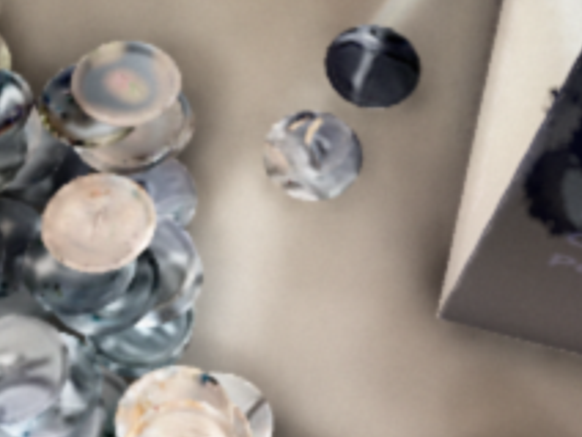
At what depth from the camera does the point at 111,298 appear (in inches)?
7.61

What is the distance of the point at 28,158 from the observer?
210mm

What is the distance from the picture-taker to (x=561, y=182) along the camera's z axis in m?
0.15

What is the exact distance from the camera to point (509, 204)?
0.538 feet

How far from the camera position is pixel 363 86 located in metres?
0.23

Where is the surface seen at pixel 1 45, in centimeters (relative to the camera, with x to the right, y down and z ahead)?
(-5.9, -3.5, 22.7)

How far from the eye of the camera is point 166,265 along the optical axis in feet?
0.67

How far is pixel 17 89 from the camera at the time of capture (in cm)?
21.3

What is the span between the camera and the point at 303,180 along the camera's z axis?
22.3cm

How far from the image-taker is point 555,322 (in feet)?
0.66
